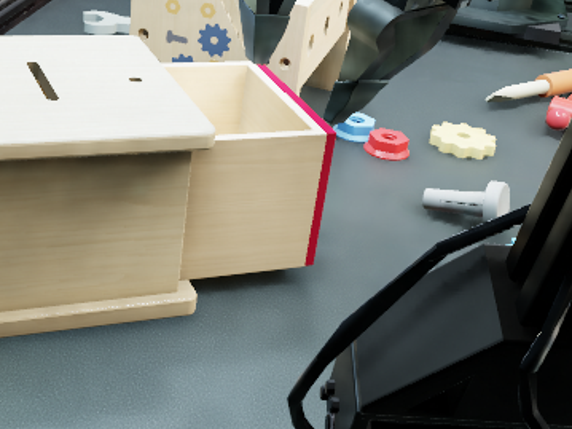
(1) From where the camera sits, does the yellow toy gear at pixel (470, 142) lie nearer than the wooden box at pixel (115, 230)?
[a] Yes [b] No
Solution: [b] No
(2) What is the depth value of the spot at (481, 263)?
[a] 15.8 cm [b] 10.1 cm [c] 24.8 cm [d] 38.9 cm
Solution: [c] 24.8 cm
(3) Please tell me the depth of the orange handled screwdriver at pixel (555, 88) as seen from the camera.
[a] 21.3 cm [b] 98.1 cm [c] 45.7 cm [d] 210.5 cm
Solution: [b] 98.1 cm
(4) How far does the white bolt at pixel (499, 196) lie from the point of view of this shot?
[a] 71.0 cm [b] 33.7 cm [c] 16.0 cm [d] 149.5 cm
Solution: [a] 71.0 cm
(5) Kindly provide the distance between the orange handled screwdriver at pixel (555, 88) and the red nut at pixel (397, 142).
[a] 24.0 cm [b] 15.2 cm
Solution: [a] 24.0 cm
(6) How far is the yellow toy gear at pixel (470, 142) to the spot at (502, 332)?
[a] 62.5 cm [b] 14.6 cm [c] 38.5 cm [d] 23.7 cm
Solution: [a] 62.5 cm
